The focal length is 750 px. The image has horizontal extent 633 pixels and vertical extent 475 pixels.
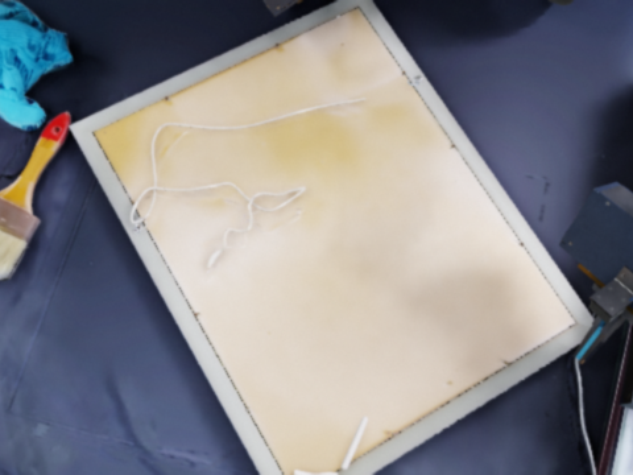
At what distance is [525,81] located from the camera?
91.8 cm

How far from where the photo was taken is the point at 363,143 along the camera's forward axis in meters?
0.861

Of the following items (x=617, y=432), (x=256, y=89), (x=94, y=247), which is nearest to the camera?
(x=617, y=432)

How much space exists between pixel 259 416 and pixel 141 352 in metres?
0.142

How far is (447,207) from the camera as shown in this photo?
0.844m

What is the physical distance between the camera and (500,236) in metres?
0.838

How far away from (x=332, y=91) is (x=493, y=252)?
0.262 meters

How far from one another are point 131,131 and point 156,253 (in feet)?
0.485

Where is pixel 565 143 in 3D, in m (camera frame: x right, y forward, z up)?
(0.297, 0.897, 0.113)

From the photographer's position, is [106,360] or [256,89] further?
[256,89]

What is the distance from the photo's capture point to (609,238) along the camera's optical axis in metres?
0.718

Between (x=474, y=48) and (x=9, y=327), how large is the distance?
0.629 meters

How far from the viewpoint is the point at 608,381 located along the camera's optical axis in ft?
2.680

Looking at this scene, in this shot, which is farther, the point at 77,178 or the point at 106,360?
the point at 77,178

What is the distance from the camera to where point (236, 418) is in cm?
75.8

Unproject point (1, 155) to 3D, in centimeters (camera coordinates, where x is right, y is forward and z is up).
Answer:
(-35.4, 84.0, 9.3)

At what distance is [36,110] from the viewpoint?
2.749ft
